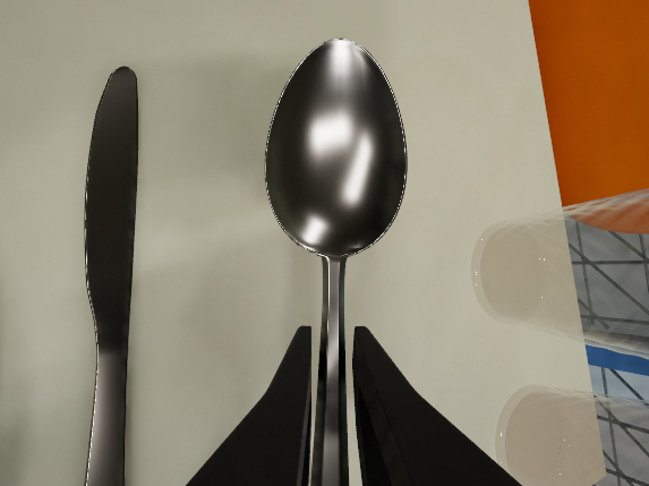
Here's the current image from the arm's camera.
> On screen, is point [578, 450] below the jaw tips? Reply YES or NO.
YES
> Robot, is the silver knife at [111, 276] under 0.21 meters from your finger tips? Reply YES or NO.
YES
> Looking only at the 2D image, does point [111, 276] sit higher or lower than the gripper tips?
higher
